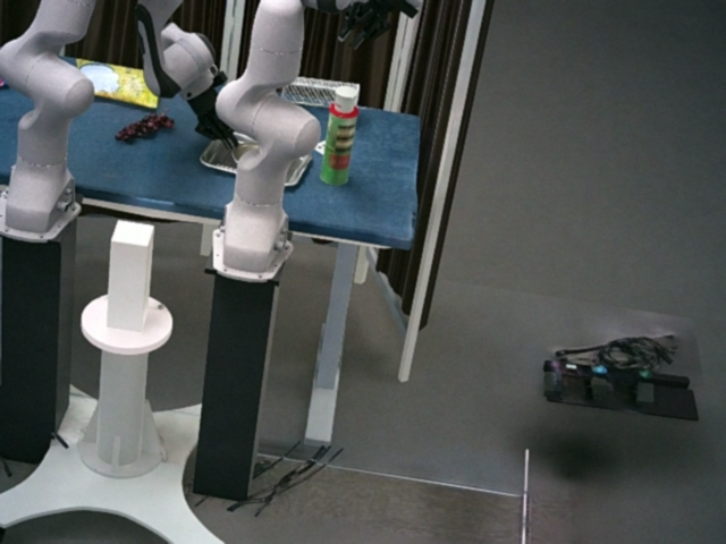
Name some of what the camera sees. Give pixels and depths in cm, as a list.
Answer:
- white mesh rack [330,90]: 422.3 cm
- green can [337,145]: 391.9 cm
- black electronic equipment [574,385]: 467.6 cm

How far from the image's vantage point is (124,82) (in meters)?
4.174

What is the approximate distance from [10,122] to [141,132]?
1.061 ft

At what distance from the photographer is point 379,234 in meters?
3.848

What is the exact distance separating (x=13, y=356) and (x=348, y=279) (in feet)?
2.943

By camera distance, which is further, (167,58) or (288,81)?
(167,58)

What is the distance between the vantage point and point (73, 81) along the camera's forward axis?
3468mm

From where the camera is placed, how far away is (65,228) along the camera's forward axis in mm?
3665

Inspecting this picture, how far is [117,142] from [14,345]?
0.562 meters

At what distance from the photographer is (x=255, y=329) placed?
379.0 cm

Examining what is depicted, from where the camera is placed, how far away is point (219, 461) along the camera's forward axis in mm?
4043

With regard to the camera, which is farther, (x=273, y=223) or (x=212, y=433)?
(x=212, y=433)

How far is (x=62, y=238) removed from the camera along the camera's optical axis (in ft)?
11.944

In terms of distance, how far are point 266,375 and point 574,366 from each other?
112.9 centimetres

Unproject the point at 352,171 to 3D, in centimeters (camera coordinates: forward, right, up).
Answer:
(405.1, -2.7, 25.2)

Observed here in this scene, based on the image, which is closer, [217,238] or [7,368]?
[217,238]

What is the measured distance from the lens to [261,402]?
13.096 ft

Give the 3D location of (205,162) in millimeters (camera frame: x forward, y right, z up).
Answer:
(3956, -385, 268)
